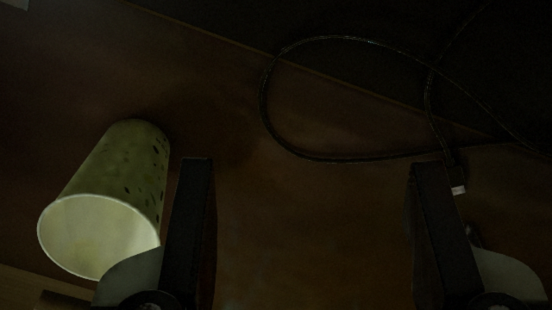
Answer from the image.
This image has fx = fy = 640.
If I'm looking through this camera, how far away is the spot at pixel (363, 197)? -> 56.7 cm
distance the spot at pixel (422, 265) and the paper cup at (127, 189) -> 34.4 cm
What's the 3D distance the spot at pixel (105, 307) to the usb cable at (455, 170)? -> 45.1 cm
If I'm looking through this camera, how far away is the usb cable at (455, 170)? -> 52.8 cm
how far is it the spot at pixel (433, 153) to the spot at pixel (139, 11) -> 26.2 cm
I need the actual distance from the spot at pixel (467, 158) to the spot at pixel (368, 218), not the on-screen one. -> 10.5 cm
